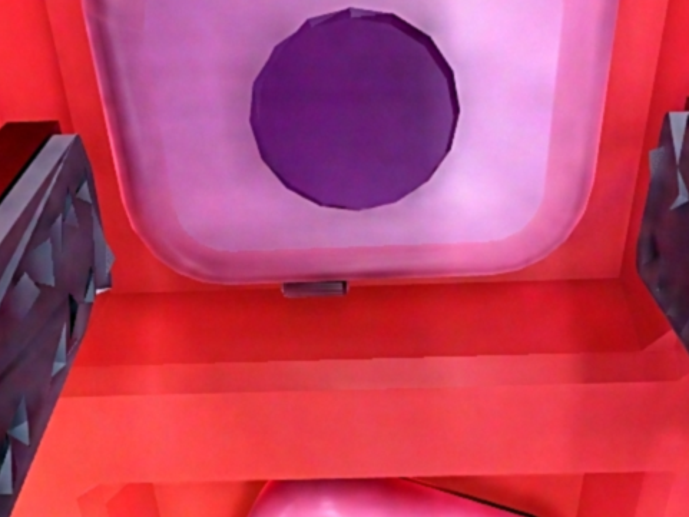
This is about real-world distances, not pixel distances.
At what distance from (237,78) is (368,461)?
46 mm

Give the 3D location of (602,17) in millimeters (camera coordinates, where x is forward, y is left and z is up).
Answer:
(71, -21, 20)

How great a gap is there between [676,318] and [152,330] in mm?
54

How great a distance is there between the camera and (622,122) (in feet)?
0.280

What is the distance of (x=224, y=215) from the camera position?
3.07 inches

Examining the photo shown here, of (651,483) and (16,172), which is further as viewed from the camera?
(651,483)

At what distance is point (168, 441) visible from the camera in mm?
91

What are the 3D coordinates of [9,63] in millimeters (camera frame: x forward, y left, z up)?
(75, 30, 18)

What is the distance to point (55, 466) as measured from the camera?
0.093 meters

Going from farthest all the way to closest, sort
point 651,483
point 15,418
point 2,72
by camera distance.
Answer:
1. point 651,483
2. point 2,72
3. point 15,418

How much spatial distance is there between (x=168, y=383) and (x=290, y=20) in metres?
0.041

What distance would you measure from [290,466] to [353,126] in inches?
1.62

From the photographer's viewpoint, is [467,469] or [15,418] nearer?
[15,418]

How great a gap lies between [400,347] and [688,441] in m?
0.034

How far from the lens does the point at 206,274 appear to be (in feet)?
0.269

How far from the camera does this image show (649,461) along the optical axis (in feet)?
0.305

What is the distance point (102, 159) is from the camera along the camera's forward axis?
0.285 ft

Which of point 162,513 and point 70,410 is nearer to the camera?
point 70,410

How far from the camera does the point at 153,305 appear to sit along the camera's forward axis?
9.4 cm

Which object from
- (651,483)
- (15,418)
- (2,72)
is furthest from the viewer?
(651,483)

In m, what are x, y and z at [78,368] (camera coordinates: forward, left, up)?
(0.089, 0.029, -0.012)

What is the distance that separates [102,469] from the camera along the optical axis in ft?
0.306
